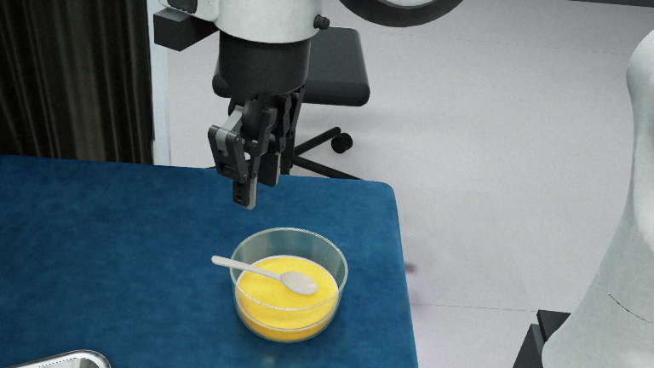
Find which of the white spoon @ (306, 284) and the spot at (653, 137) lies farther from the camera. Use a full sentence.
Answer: Given the white spoon @ (306, 284) and the spot at (653, 137), the farther one from the lens is the white spoon @ (306, 284).
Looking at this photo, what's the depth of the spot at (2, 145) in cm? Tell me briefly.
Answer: The depth of the spot at (2, 145) is 100.4cm.
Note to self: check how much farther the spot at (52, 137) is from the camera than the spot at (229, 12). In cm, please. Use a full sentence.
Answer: The front-to-back separation from the spot at (229, 12) back to the spot at (52, 137) is 58.6cm.
